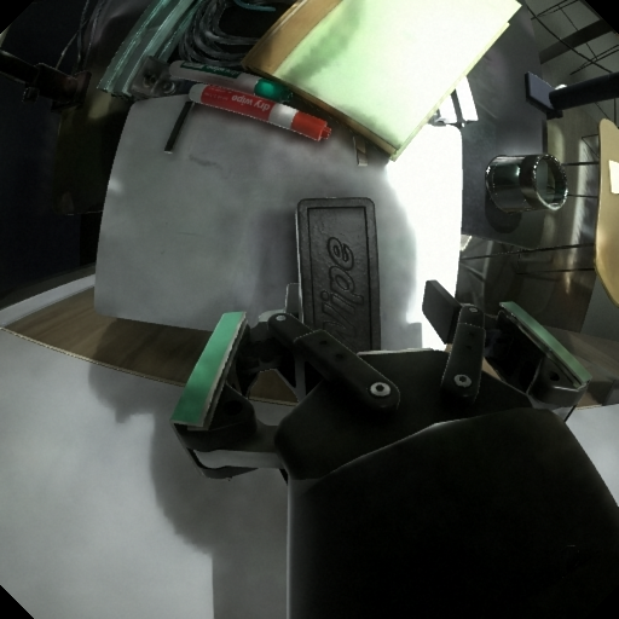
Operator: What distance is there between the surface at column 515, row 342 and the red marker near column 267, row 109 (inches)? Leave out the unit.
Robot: 8.5
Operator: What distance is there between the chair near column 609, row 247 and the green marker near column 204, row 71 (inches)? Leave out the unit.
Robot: 36.1
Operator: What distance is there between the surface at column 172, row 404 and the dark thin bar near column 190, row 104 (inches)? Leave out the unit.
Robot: 14.0
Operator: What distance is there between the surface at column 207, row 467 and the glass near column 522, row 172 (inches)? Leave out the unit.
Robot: 11.8
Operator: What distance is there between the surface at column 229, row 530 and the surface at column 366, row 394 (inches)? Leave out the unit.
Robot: 9.1
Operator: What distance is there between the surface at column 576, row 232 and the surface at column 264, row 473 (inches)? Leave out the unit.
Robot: 78.4
